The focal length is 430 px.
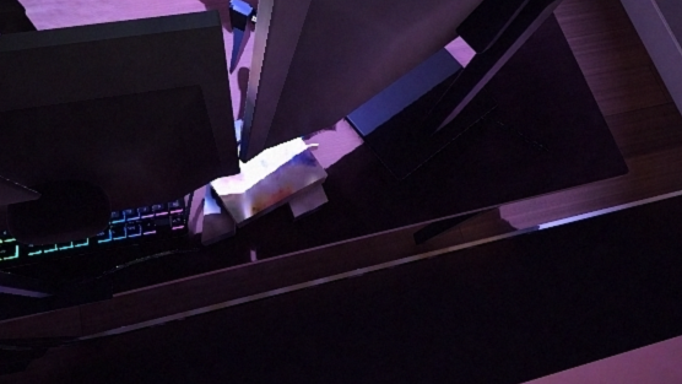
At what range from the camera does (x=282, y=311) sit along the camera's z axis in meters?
1.291

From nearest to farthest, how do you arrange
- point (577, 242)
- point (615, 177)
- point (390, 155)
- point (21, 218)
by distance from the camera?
point (21, 218), point (390, 155), point (615, 177), point (577, 242)

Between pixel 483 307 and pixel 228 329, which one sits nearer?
pixel 228 329

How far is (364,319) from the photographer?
1.330 metres

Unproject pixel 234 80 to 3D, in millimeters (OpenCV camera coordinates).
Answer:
(-169, -176, 674)

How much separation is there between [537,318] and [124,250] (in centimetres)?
129.4

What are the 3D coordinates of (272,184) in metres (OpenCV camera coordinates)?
(-0.092, -0.010, 0.569)

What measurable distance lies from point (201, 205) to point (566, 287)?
51.20 inches

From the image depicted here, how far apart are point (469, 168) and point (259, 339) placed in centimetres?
84.9

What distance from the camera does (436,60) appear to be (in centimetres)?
73.9

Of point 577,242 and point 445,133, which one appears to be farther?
point 577,242

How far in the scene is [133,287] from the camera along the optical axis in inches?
21.83

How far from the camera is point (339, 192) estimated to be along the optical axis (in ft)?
2.131

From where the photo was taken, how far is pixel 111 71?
9.20 inches

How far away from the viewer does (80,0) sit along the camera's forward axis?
0.667 m

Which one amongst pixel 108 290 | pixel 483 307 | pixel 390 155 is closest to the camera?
pixel 108 290

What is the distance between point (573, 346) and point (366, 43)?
1.438 metres

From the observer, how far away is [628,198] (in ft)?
5.338

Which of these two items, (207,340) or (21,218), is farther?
(207,340)

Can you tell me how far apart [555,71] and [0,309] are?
913mm

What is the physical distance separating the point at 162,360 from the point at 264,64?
1175mm

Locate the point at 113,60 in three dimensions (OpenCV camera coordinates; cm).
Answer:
(-12.3, -7.1, 22.4)

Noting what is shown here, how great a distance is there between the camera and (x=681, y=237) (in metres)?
1.616
